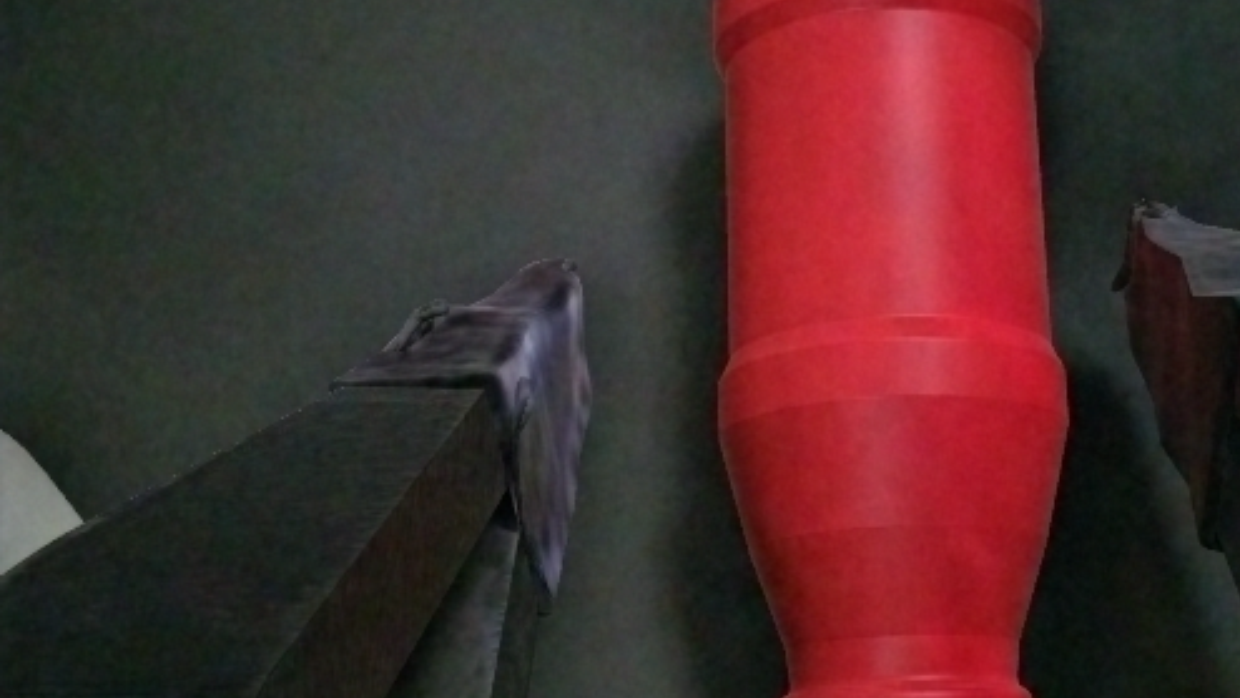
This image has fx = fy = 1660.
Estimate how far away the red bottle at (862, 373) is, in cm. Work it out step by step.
Actual size ≈ 2.9 cm
Edges: (720, 378), (1064, 367)
Apparent size = √((1064 − 720)² + (378 − 367)²) = 344 px
Depth = focal length × actual size / apparent size = 1660 × 2.9 / 344 = 14.0 cm
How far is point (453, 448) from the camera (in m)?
0.113
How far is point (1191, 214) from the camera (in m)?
0.164
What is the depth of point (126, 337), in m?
0.165
